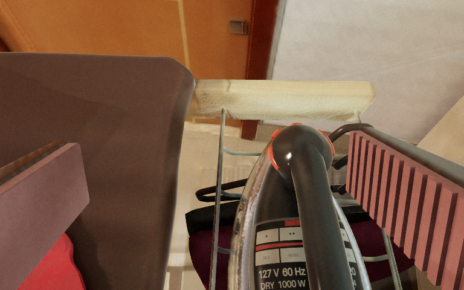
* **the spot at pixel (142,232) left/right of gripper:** Left.
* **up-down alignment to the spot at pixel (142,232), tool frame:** Down by 10.5cm.
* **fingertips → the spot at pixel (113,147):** 21.2cm.
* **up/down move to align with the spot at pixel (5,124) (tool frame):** Down by 3.5cm.
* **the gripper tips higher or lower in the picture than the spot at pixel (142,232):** Higher.
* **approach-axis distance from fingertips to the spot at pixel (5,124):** 20.7cm.
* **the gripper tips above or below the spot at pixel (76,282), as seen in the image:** Above.
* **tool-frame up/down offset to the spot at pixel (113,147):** Down by 5.2cm.
